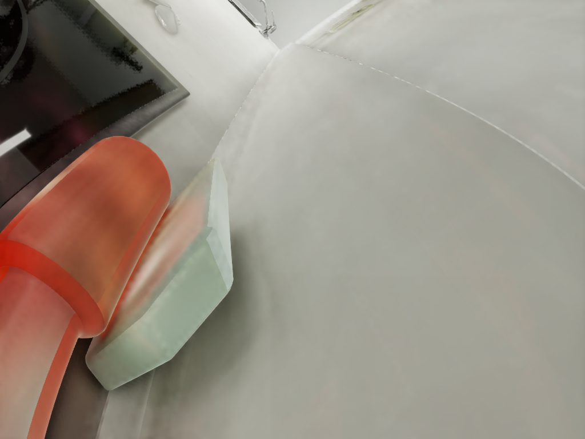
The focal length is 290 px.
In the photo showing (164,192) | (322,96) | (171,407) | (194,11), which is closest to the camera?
(171,407)

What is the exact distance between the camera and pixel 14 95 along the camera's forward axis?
61 mm

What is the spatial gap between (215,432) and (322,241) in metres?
0.043

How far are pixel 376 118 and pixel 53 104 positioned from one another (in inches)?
4.41

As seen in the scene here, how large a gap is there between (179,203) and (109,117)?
6.5cm

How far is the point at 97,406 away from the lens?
4.9 cm

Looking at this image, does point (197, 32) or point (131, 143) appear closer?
point (131, 143)

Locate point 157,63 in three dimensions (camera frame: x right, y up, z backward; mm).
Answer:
(-90, 104, -163)

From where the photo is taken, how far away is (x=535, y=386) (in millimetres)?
19

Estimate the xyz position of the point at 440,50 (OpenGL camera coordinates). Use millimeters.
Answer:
(82, 94, -131)

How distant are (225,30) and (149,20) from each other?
37.0 centimetres

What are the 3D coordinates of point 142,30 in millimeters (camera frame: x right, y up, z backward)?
(-123, 155, -185)

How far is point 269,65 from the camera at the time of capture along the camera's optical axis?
0.697 m

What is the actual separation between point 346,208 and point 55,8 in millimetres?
183

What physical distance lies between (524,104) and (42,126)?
0.153m

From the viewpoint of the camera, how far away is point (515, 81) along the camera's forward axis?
0.074m

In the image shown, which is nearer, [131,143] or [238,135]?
[131,143]

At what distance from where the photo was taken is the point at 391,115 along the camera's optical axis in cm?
7.7

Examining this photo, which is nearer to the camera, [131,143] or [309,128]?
[131,143]

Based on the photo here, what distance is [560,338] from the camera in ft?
0.064

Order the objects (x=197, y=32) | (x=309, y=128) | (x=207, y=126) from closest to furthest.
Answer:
(x=309, y=128) → (x=207, y=126) → (x=197, y=32)

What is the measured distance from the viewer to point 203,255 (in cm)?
4.2

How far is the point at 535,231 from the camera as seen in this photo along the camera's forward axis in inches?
1.14
